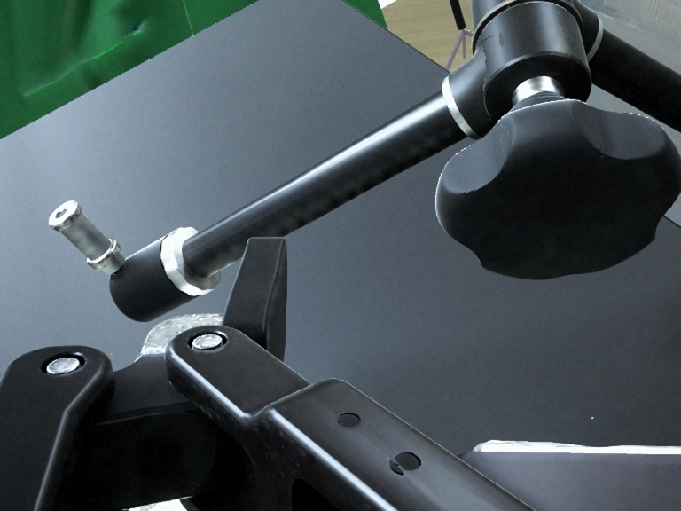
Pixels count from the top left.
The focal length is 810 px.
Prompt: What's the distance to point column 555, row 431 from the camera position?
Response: Roughly 43.0 centimetres.

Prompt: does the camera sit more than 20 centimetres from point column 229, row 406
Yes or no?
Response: No.

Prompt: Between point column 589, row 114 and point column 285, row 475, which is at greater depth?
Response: Point column 589, row 114 is farther.

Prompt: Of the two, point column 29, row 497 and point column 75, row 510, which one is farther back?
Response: I'd go with point column 75, row 510.

